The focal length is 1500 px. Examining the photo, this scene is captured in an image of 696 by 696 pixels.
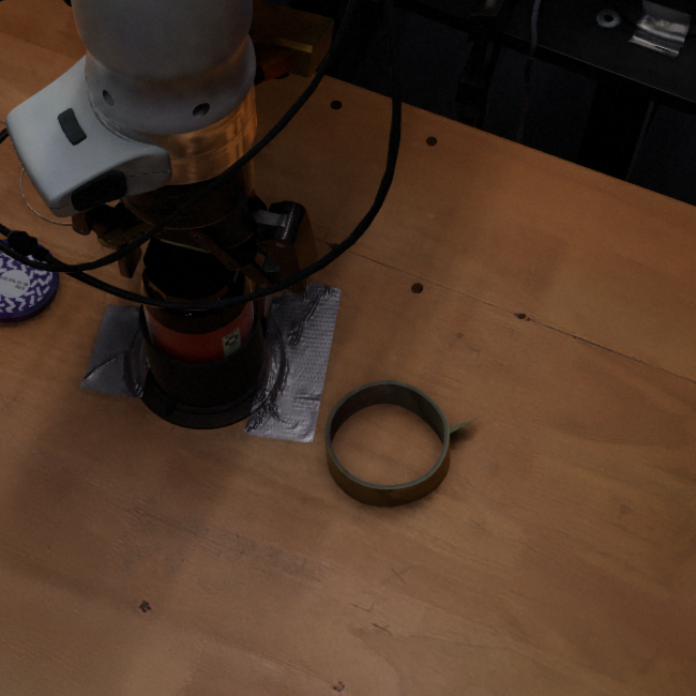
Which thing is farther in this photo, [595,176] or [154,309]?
[595,176]

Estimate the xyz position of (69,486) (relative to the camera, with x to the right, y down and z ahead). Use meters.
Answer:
(-0.189, 0.094, 1.009)

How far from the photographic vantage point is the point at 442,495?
1011 millimetres

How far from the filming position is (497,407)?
104.3 centimetres

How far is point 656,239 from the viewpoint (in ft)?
3.65

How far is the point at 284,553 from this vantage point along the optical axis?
989mm

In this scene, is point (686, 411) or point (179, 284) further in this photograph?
point (686, 411)

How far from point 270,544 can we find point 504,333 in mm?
231

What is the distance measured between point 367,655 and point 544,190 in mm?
387

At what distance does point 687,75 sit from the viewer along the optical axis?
120.4 centimetres

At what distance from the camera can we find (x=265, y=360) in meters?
1.05

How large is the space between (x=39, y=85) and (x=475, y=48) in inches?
14.23

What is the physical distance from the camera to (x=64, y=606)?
0.97 m

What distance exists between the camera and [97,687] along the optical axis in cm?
94.3

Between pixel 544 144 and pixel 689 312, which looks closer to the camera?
pixel 689 312

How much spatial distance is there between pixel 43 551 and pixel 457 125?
45.3 centimetres

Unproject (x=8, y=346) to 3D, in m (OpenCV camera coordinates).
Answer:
(-0.240, -0.001, 1.060)

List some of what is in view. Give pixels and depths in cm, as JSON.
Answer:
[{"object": "dark holder", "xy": [181, 399], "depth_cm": 102.9}, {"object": "tape roll", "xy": [386, 393], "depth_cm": 103.1}]
